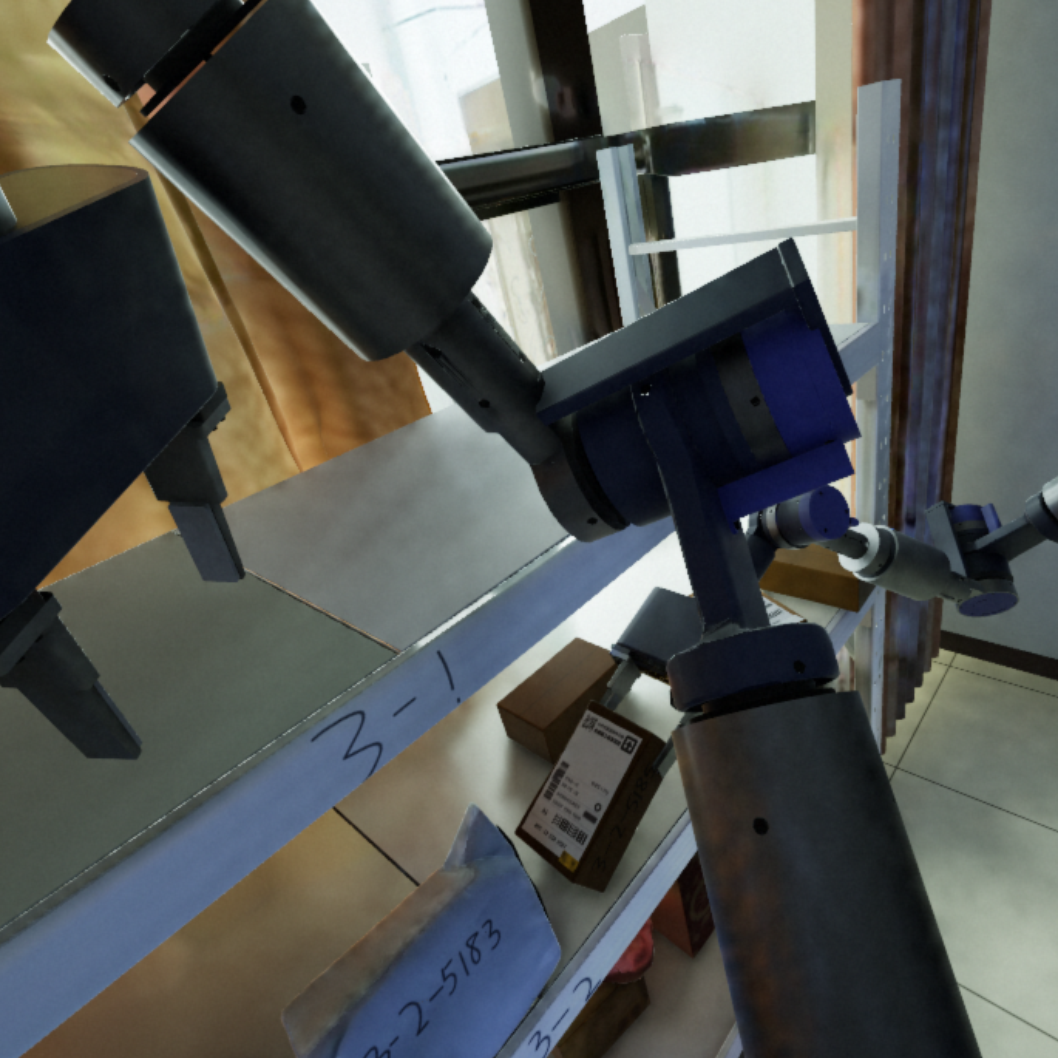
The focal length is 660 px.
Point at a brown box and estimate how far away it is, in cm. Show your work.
Pixel: (592, 779)
Endpoints: (555, 869), (637, 724)
Size in pixels = sqrt((637 - 555)**2 + (869 - 724)**2) = 167 px
Actual size ~ 14.7 cm
Depth = focal length * actual size / size in pixels = 660 * 14.7 / 167 = 58.1 cm
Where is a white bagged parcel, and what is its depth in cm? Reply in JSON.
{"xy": [433, 958], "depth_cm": 47.3}
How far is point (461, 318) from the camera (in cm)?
26.0
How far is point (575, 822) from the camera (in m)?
0.607
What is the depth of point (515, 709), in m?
0.775
